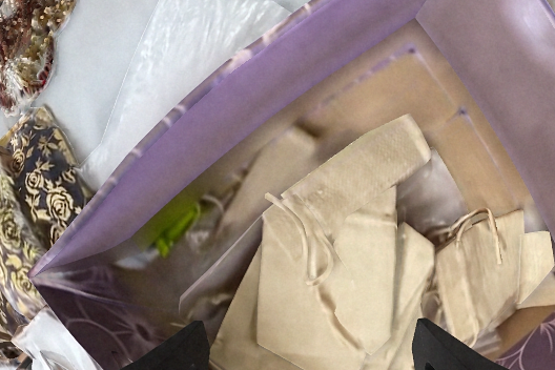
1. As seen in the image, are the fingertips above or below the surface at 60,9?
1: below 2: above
1
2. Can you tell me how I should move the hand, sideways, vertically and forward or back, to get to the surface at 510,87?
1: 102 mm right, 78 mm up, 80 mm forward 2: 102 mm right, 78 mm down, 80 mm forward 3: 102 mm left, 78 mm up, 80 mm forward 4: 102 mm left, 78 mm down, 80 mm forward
1
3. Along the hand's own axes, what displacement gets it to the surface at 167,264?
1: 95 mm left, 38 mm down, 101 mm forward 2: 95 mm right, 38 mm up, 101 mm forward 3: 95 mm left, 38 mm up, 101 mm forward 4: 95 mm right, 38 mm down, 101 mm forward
1
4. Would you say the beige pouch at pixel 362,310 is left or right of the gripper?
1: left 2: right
2
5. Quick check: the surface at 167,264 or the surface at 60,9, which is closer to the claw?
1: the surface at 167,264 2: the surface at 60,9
1
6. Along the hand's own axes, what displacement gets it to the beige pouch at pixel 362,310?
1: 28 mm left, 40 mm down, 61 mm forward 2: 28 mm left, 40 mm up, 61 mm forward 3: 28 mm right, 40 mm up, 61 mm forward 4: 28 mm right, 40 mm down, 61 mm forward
4
